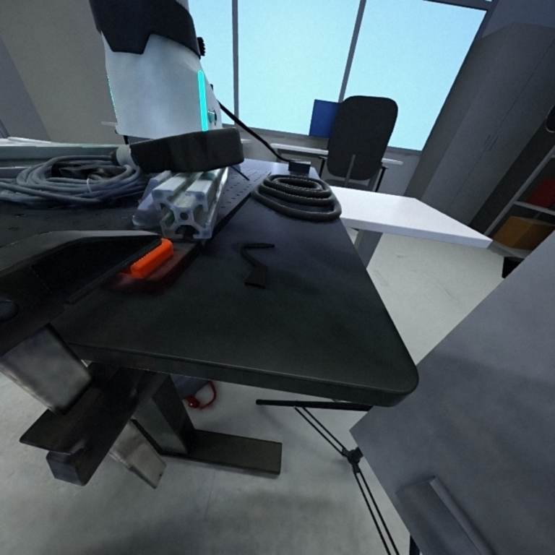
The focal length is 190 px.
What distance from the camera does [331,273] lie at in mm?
167

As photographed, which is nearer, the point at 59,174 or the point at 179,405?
the point at 59,174

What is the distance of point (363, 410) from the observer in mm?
408

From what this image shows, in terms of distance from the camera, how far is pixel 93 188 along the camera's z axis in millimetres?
195

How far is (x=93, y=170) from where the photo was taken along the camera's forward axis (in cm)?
21.4

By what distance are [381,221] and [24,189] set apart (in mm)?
609

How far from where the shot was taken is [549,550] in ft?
0.478

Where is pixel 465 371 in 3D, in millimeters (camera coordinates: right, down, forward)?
(173, 86, 175)

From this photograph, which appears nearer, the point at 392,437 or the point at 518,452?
the point at 518,452

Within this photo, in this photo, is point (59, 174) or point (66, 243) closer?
point (66, 243)

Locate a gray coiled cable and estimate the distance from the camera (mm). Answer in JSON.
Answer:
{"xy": [68, 188], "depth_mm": 188}

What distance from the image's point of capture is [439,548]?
0.216 m

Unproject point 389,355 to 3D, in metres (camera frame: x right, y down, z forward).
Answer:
(0.062, 0.043, 0.105)

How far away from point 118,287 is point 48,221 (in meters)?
0.122

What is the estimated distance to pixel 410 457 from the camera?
0.803 ft

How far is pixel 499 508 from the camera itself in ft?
0.556

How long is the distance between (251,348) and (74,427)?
94 millimetres

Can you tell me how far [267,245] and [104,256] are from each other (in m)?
0.124
